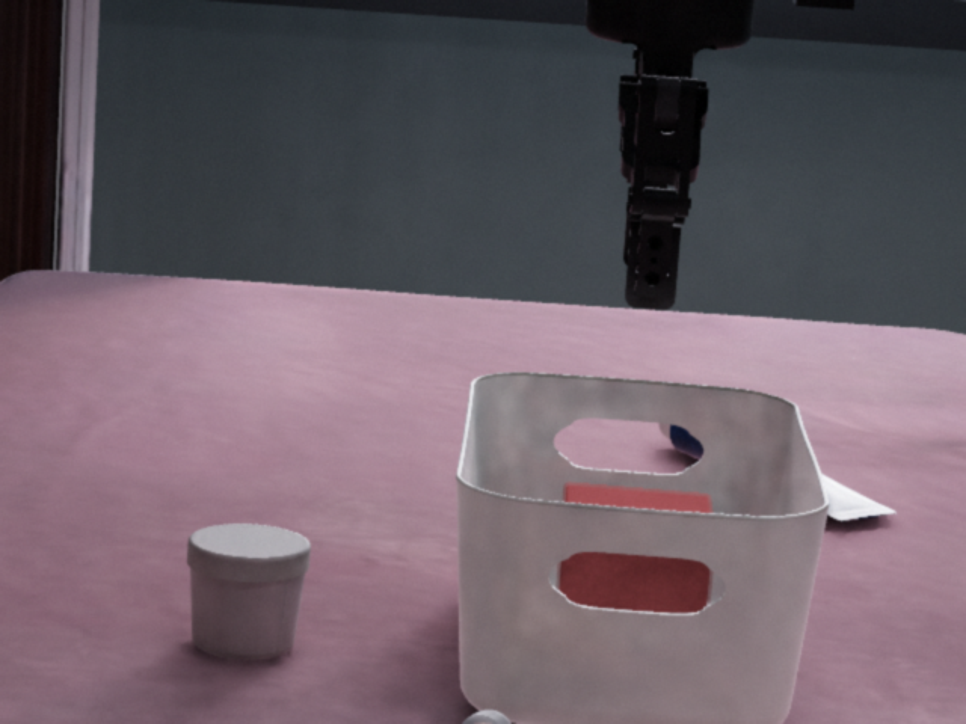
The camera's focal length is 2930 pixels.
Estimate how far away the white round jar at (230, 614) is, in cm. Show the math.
True size ≈ 4.8 cm
Opposite edges: (191, 612), (297, 618)
Size in pixels = √((297 − 191)² + (618 − 612)²) = 106 px
Distance = focal length × true size ÷ size in pixels = 2930 × 4.8 ÷ 106 = 132.7 cm
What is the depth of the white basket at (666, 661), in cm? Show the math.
True size ≈ 15.6 cm
Opposite edges: (457, 548), (820, 548)
Size in pixels = 820 − 457 = 363 px
Distance = focal length × true size ÷ size in pixels = 2930 × 15.6 ÷ 363 = 125.9 cm
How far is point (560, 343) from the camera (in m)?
2.043
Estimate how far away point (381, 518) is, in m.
1.585
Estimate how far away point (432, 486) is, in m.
1.655
